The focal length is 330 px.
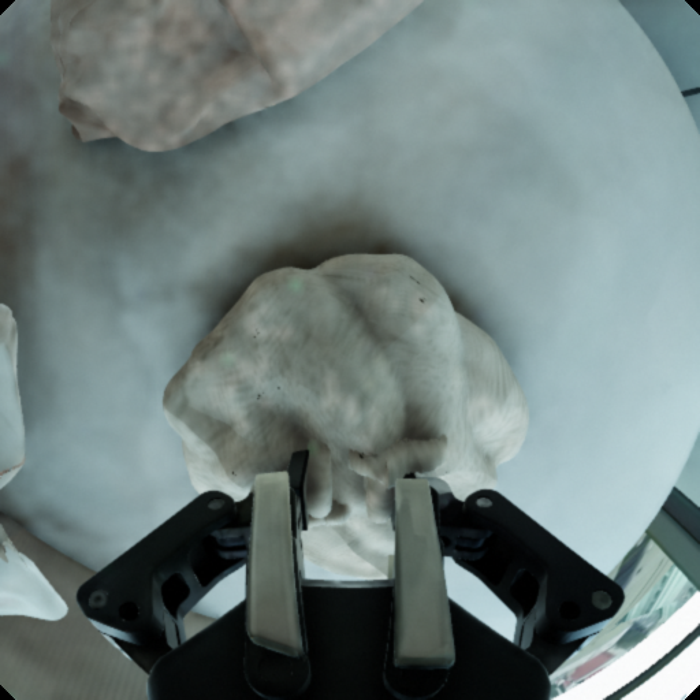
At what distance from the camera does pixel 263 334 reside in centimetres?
11.2

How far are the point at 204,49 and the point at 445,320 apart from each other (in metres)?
0.137

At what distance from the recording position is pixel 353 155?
0.127 meters

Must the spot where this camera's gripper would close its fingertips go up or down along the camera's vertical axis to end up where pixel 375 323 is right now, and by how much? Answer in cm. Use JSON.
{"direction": "up", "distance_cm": 5.4}

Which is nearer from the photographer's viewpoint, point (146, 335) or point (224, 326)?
point (224, 326)

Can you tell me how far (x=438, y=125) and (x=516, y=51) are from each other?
76 millimetres

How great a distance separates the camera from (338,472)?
0.118 m

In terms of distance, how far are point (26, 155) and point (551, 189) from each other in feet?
0.959

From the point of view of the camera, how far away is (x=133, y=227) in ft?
0.413

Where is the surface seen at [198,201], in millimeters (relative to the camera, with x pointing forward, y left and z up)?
(127, 66, 65)

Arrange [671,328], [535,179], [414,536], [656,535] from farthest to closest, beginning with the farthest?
[656,535]
[671,328]
[535,179]
[414,536]

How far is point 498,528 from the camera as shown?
79mm

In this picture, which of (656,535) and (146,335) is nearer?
(146,335)

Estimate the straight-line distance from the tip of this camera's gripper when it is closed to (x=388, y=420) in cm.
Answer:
3.8

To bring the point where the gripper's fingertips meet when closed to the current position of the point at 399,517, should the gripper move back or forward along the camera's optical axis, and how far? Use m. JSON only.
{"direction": "back", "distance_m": 0.063}

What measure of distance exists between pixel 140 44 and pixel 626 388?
12.54 inches

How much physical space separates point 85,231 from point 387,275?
0.490 feet

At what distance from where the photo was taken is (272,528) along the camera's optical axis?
2.81 inches

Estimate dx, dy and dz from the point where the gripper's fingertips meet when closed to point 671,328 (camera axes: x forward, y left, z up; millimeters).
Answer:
(29, -246, 61)

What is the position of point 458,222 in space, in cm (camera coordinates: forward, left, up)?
(13.9, -5.0, 5.8)

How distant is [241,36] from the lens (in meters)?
0.081

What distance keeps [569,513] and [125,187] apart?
0.369m

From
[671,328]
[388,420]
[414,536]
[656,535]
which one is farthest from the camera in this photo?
[656,535]

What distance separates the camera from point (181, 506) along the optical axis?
17.4cm

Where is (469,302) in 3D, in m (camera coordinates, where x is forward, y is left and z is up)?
(0.151, -0.057, 0.022)

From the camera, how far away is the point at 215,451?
12.1 cm

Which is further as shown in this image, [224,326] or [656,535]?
[656,535]
